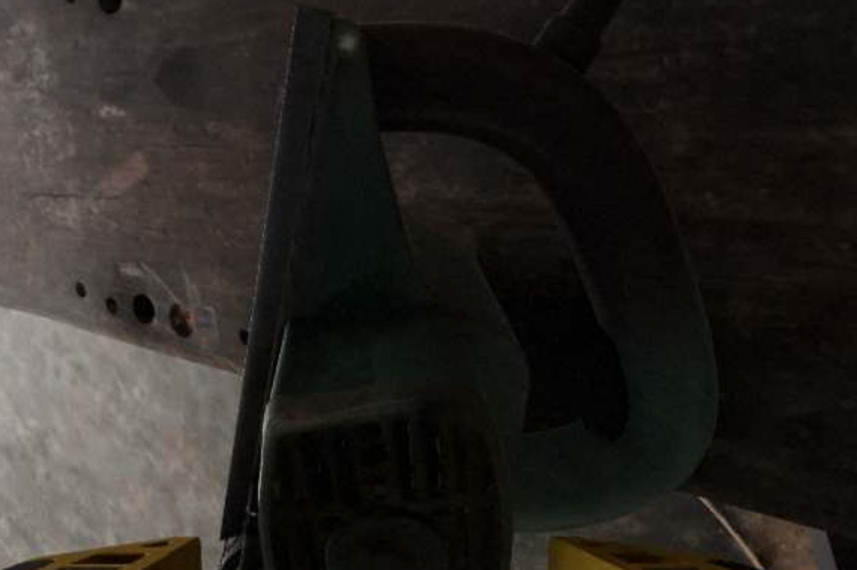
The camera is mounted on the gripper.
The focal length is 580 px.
Fingertip proximity: the surface at (324, 119) or the surface at (233, 221)?
Answer: surface at (324, 119)
What's the distance from the claw tips to the surface at (141, 69)? Answer in cm. No need to be exact. Number only.
Answer: 31
